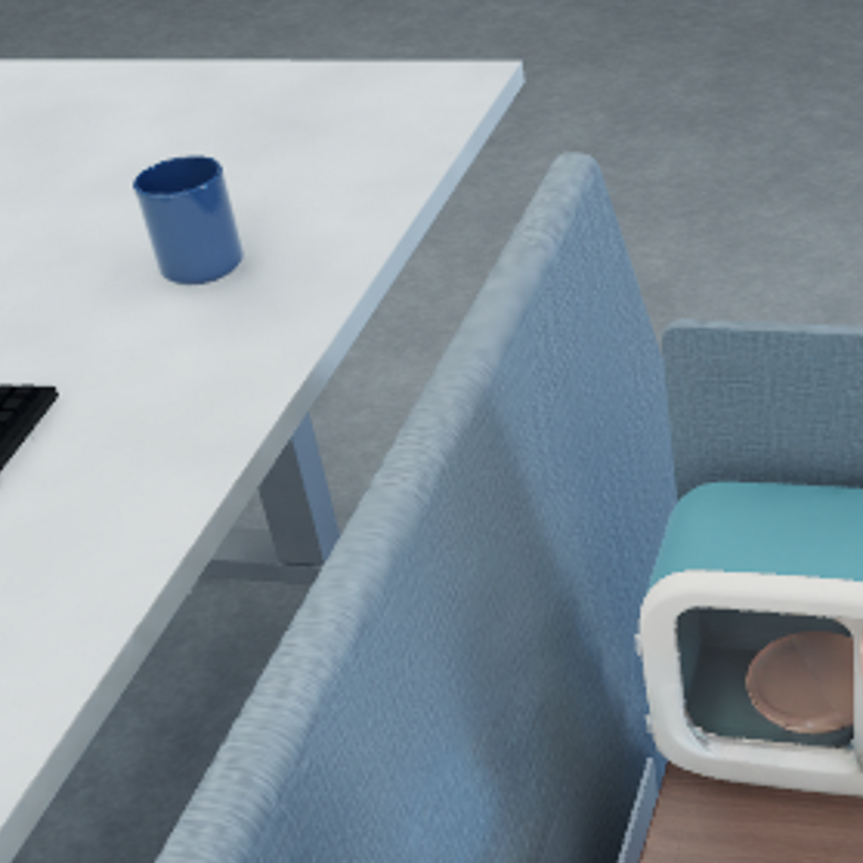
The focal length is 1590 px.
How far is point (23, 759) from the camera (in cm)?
98.0
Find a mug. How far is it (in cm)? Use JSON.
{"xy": [177, 199], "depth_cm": 140.5}
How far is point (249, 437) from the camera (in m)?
1.247
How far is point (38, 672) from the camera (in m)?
1.044
